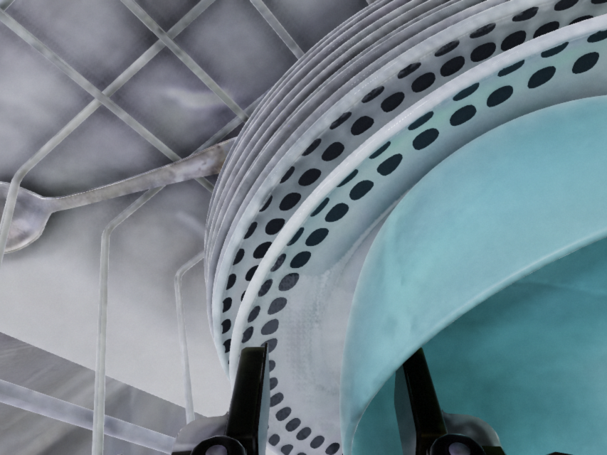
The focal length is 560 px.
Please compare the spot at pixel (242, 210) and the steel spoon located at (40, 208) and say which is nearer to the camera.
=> The spot at pixel (242, 210)
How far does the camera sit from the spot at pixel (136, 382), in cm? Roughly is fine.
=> Approximately 35 cm
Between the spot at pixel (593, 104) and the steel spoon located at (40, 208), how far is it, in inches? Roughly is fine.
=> Approximately 9 in
